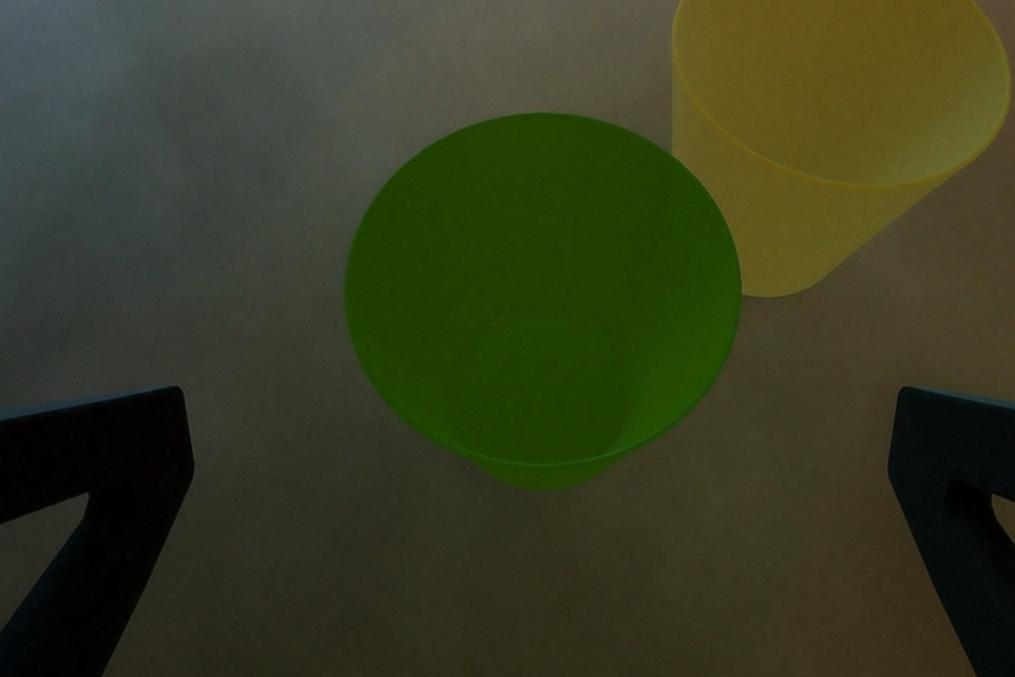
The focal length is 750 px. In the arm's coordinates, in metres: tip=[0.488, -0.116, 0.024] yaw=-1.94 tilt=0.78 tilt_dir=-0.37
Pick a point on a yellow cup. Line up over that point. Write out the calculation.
Yellow cup: at (875, 53)
Spot straight below the gripper: (542, 471)
Error right in the picture ≈ 0.095 m
Error up in the picture ≈ 0.123 m
Picture right, in the arm's axes = (cos(yaw), sin(yaw)) = (cos(-1.94), sin(-1.94)) = (-0.361, -0.933)
Picture up, in the arm's axes = (-sin(yaw), cos(yaw)) = (0.933, -0.361)
Move = error right × picture right + error up × picture up = 0.095 × (-0.361, -0.933) + 0.123 × (0.933, -0.361) = (0.080, -0.133) m
Goal = tip + move = (0.488, -0.116) + (0.080, -0.133) = (0.568, -0.249) m
Length of the move = √(0.080² + (-0.133)²) = 0.155 m
Already lined up (within 0.02 m)? 0.155 ≥ 0.02, so no
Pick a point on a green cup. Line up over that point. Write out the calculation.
Green cup: at (515, 249)
Spot straight below the gripper: (542, 471)
Error right in the picture ≈ -0.008 m
Error up in the picture ≈ 0.071 m
Picture right, in the arm's axes = (cos(yaw), sin(yaw)) = (cos(-1.94), sin(-1.94)) = (-0.361, -0.933)
Picture up, in the arm's axes = (-sin(yaw), cos(yaw)) = (0.933, -0.361)
Move = error right × picture right + error up × picture up = -0.008 × (-0.361, -0.933) + 0.071 × (0.933, -0.361) = (0.069, -0.018) m
Goal = tip + move = (0.488, -0.116) + (0.069, -0.018) = (0.557, -0.134) m
Length of the move = √(0.069² + (-0.018)²) = 0.071 m
Already lined up (within 0.02 m)? 0.071 ≥ 0.02, so no
